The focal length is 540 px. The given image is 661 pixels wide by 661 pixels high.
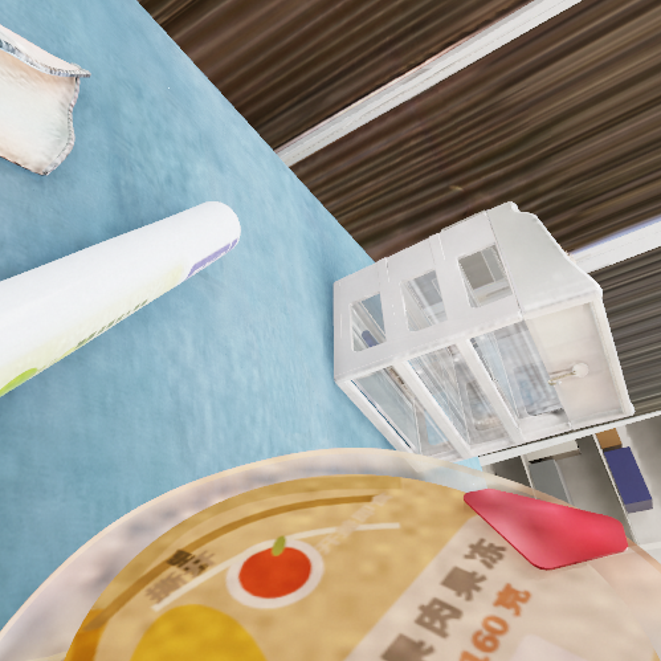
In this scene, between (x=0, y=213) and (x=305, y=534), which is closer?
(x=305, y=534)

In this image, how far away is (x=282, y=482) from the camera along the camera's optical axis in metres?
0.104

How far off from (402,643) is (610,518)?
4.3 centimetres

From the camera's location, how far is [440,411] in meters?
0.581

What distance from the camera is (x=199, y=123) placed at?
18.29 inches

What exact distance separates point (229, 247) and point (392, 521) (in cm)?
30.5

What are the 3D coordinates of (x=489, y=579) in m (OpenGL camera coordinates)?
(0.022, -0.035, -0.078)

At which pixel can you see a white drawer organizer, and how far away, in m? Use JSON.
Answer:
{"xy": [535, 311], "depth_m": 0.469}

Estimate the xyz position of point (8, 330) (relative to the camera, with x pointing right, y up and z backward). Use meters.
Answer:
(-0.113, 0.000, -0.184)

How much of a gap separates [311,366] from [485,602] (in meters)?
0.430

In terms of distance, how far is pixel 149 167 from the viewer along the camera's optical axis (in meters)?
0.369

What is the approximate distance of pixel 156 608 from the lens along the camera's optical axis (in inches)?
2.93

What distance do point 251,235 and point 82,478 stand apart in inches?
11.45

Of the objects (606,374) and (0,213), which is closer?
(0,213)

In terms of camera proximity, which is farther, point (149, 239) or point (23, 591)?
point (149, 239)

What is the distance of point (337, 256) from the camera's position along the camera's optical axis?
0.692 meters

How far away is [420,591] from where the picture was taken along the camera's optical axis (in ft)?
0.250

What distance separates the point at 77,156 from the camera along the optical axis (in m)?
0.305
